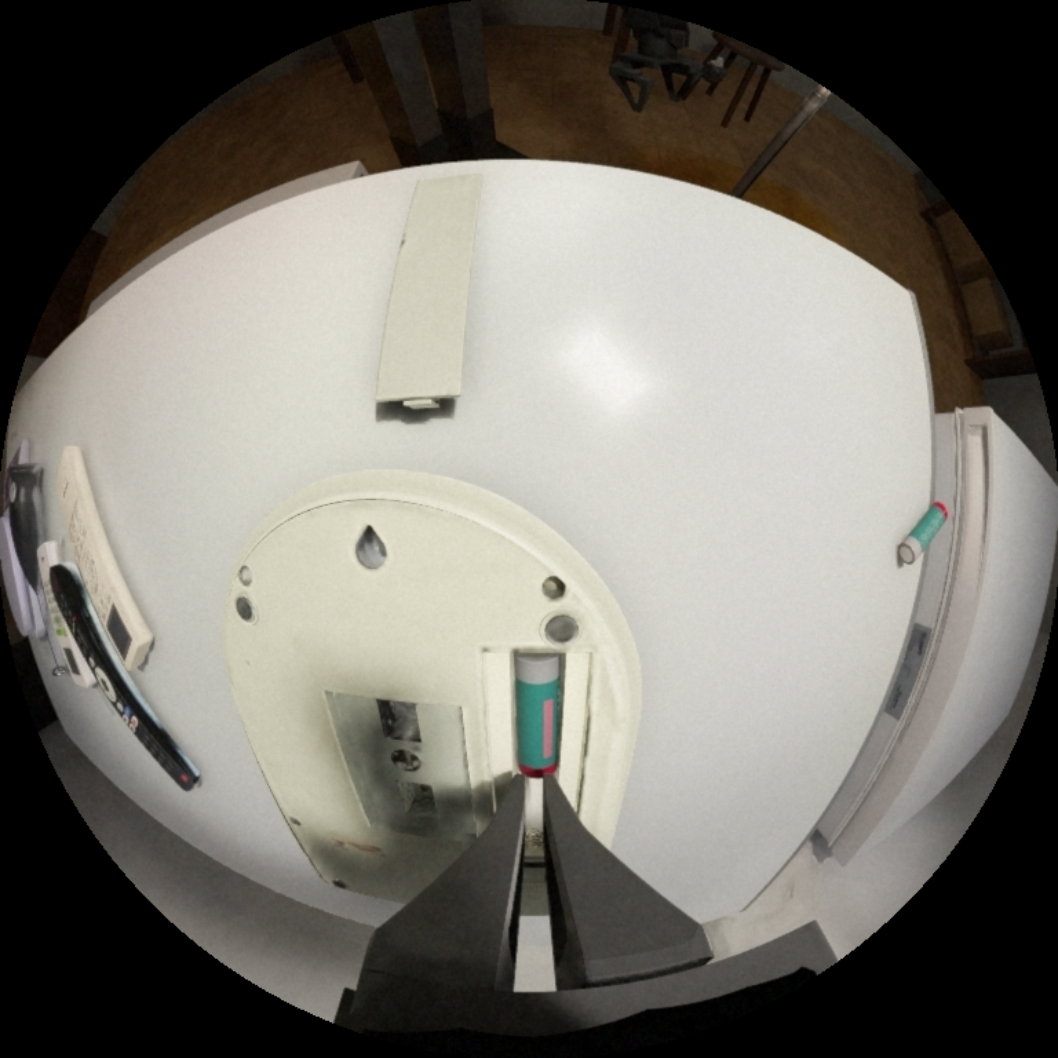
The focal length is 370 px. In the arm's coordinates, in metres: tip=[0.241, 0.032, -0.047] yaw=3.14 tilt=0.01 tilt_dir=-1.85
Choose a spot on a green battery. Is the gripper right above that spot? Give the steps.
Green battery: pixel (532, 682)
Spot straight below the gripper: (533, 771)
Error right in the picture ~ 0.000 m
Error up in the picture ~ 0.038 m
Picture right, in the arm's axes = (cos(yaw), sin(yaw)) = (cos(3.14), sin(3.14)) = (-1.000, 0.002)
Picture up, in the arm's axes = (-sin(yaw), cos(yaw)) = (-0.002, -1.000)
Move = error right * picture right + error up * picture up = 0.000 * (-1.000, 0.002) + 0.038 * (-0.002, -1.000) = (0.000, -0.038) m
Target = tip + move = (0.241, 0.032) + (0.000, -0.038) = (0.241, -0.006) m
Length of the move = sqrt(0.000**2 + (-0.038)**2) = 0.038 m
Lined up (within 0.02 m)? 0.038 >= 0.02, so no
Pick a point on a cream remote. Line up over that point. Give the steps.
Cream remote: pixel (135, 641)
Spot straight below the gripper: (533, 771)
Error right in the picture ~ -0.231 m
Error up in the picture ~ 0.015 m
Picture right, in the arm's axes = (cos(yaw), sin(yaw)) = (cos(3.14), sin(3.14)) = (-1.000, 0.002)
Picture up, in the arm's axes = (-sin(yaw), cos(yaw)) = (-0.002, -1.000)
Move = error right * picture right + error up * picture up = -0.231 * (-1.000, 0.002) + 0.015 * (-0.002, -1.000) = (0.231, -0.015) m
Target = tip + move = (0.241, 0.032) + (0.231, -0.015) = (0.472, 0.017) m
Length of the move = sqrt(0.231**2 + (-0.015)**2) = 0.231 m
Lined up already (within 0.02 m)? 0.231 >= 0.02, so no
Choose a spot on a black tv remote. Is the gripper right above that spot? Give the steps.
Black tv remote: pixel (194, 770)
Spot straight below the gripper: (533, 771)
Error right in the picture ~ -0.246 m
Error up in the picture ~ -0.099 m
Picture right, in the arm's axes = (cos(yaw), sin(yaw)) = (cos(3.14), sin(3.14)) = (-1.000, 0.002)
Picture up, in the arm's axes = (-sin(yaw), cos(yaw)) = (-0.002, -1.000)
Move = error right * picture right + error up * picture up = -0.246 * (-1.000, 0.002) + (-0.099) * (-0.002, -1.000) = (0.246, 0.099) m
Target = tip + move = (0.241, 0.032) + (0.246, 0.099) = (0.487, 0.131) m
Length of the move = sqrt(0.246**2 + 0.099**2) = 0.265 m
Lined up (within 0.02 m)? 0.265 >= 0.02, so no
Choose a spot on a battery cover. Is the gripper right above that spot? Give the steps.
Battery cover: pixel (433, 241)
Spot straight below the gripper: (533, 771)
Error right in the picture ~ -0.036 m
Error up in the picture ~ 0.187 m
Picture right, in the arm's axes = (cos(yaw), sin(yaw)) = (cos(3.14), sin(3.14)) = (-1.000, 0.002)
Picture up, in the arm's axes = (-sin(yaw), cos(yaw)) = (-0.002, -1.000)
Move = error right * picture right + error up * picture up = -0.036 * (-1.000, 0.002) + 0.187 * (-0.002, -1.000) = (0.036, -0.187) m
Target = tip + move = (0.241, 0.032) + (0.036, -0.187) = (0.277, -0.155) m
Length of the move = sqrt(0.036**2 + (-0.187)**2) = 0.190 m
Lined up (within 0.02 m)? 0.190 >= 0.02, so no
